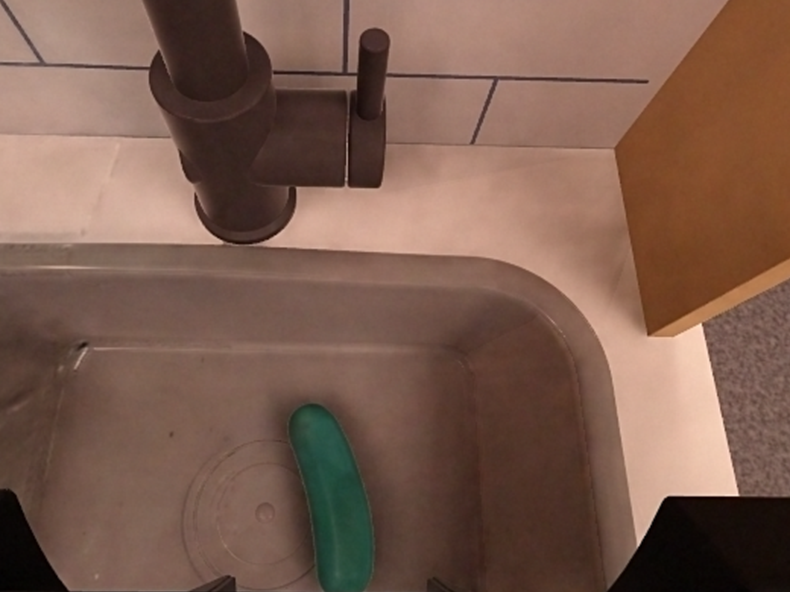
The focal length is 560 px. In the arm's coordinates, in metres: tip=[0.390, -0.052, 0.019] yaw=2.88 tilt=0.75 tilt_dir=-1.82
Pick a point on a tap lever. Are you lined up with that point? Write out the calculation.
Tap lever: pixel (371, 40)
Where the gripper would land, going straight down: (332, 569)
Offset right in the image: about 0.008 m
Offset up in the image: about 0.125 m
Image right, in the arm's axes = (cos(yaw), sin(yaw)) = (cos(2.88), sin(2.88)) = (-0.966, 0.259)
Image up, in the arm's axes = (-sin(yaw), cos(yaw)) = (-0.259, -0.966)
Move = offset right * image right + offset up * image up = 0.008 * (-0.966, 0.259) + 0.125 * (-0.259, -0.966) = (-0.040, -0.119) m
New position = tip + move = (0.390, -0.052) + (-0.040, -0.119) = (0.350, -0.171) m
Distance to move = sqrt((-0.040)^2 + (-0.119)^2) = 0.126 m
Lined up (within 0.02 m)? 0.126 >= 0.02, so no
